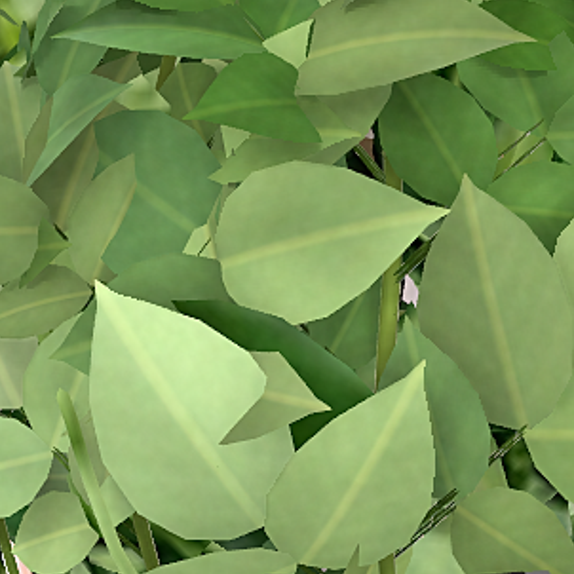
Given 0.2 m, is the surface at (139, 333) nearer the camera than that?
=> Yes
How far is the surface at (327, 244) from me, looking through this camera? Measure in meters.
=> ~0.083 m
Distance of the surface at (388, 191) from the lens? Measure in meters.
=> ~0.076 m
